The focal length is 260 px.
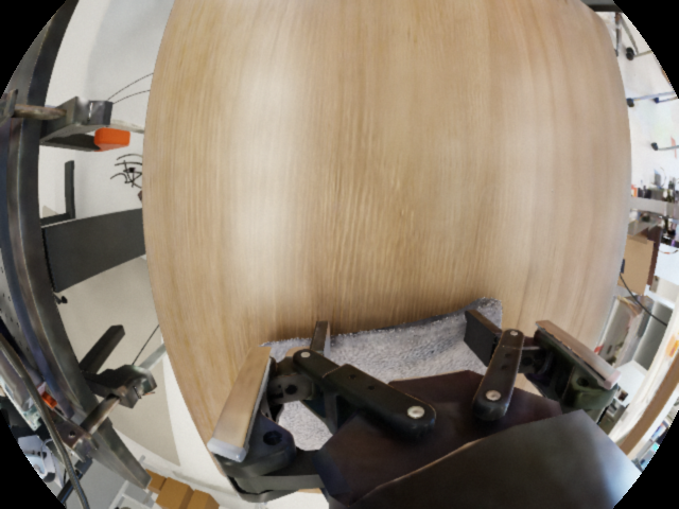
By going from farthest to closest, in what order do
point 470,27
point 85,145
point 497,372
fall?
point 85,145
point 470,27
point 497,372

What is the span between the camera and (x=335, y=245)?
0.155 meters

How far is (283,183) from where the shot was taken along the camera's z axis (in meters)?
0.146

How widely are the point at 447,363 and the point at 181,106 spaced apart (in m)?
0.253

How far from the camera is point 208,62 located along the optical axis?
125 mm

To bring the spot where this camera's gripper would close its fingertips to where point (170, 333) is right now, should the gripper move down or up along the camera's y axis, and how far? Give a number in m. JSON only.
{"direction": "down", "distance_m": 0.020}

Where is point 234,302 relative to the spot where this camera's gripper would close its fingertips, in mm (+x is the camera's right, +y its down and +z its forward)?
(-109, -12, 2)

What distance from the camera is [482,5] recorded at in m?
0.108

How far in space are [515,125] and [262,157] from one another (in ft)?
0.558

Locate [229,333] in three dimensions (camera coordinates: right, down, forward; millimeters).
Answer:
(-81, 58, 171)

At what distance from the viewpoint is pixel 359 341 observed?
0.489 ft

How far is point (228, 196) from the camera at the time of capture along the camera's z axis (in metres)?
0.148

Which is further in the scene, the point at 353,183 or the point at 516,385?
the point at 516,385

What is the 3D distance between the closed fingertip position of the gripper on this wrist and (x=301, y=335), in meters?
0.064

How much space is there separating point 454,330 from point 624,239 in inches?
9.25

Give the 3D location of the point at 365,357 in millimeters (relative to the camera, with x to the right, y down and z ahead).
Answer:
(16, 64, 150)

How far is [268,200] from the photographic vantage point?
149 millimetres

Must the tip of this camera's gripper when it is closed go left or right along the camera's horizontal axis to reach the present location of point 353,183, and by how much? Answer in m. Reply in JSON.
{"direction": "left", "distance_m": 0.029}

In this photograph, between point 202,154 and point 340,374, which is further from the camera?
point 202,154

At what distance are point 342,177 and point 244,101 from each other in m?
0.080

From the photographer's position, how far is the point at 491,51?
0.391 ft

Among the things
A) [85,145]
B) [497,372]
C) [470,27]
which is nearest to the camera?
[497,372]

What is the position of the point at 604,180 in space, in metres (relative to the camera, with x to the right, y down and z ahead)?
(0.240, -0.067, 0.137)

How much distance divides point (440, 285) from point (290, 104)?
0.489 ft

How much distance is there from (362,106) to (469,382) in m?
0.150

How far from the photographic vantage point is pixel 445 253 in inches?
6.11

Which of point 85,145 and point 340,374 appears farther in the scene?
point 85,145
